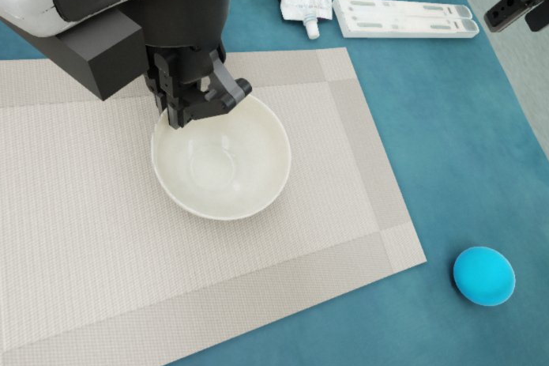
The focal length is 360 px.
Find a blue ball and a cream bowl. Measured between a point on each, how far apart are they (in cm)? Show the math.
Blue ball: at (486, 273), depth ≈ 39.6 cm
Cream bowl: at (241, 152), depth ≈ 36.6 cm
Offset across the image ≈ 29.4 cm
Depth offset = 39.6 - 36.6 = 3.0 cm
Total distance = √(offset across the image² + depth offset²) = √(29.4² + 3.0²) = 29.6 cm
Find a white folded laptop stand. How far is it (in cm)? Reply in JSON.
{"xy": [397, 14], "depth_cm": 56.7}
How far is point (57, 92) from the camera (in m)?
0.35
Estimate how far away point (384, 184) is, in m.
0.45
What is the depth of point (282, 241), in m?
0.38
